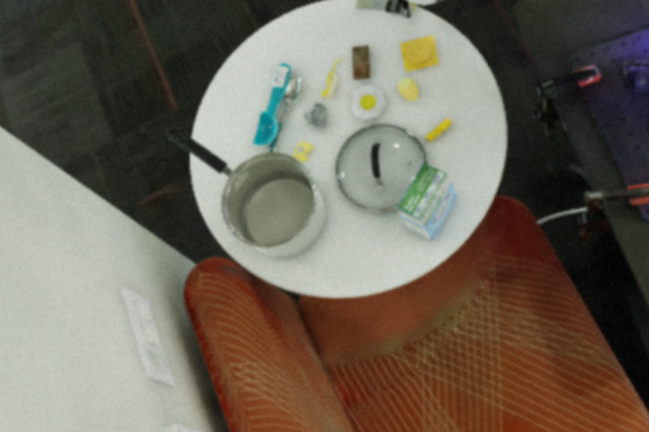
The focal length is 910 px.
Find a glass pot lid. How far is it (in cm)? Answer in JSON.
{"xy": [362, 179], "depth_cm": 165.5}
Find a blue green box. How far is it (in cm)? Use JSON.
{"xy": [431, 187], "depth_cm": 151.1}
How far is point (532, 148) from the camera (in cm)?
233.0
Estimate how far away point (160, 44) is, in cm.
283.4
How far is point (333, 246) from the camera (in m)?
1.651
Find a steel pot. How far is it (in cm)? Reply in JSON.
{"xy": [273, 188], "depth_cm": 173.0}
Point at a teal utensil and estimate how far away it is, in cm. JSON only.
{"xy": [265, 139], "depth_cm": 177.6}
